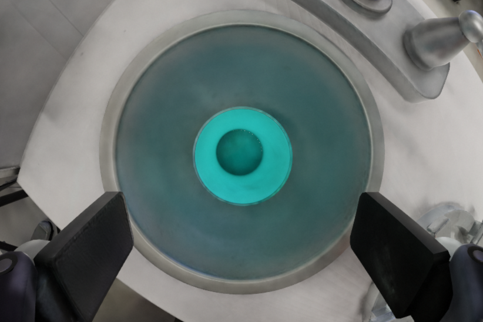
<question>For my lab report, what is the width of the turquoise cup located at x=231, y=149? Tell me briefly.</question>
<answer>0.05m</answer>
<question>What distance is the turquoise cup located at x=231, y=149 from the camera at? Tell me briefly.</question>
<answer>0.18m, roughly.</answer>
